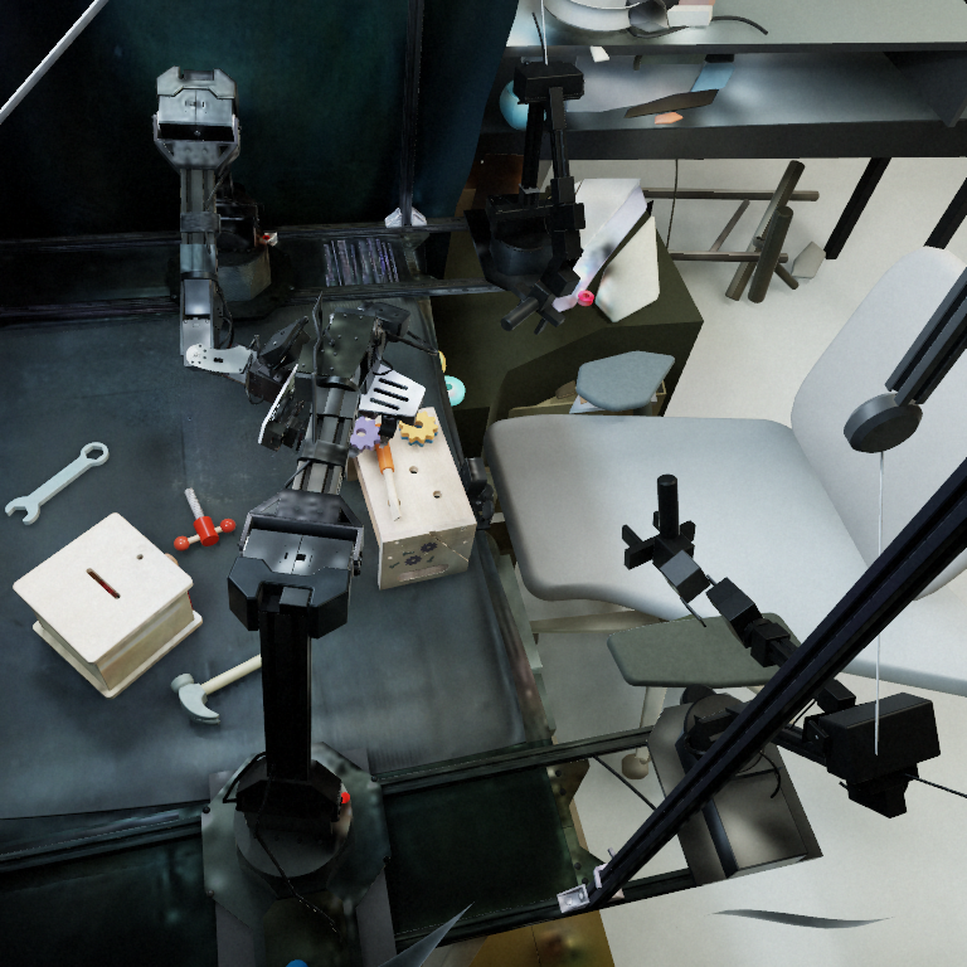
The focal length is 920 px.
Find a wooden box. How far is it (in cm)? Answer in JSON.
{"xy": [110, 553], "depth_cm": 113.0}
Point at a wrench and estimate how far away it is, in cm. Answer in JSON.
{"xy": [33, 504], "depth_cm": 127.3}
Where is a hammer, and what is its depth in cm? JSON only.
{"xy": [190, 691], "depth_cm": 112.6}
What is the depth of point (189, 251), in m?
1.14
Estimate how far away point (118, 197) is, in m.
1.59
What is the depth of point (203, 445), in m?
1.38
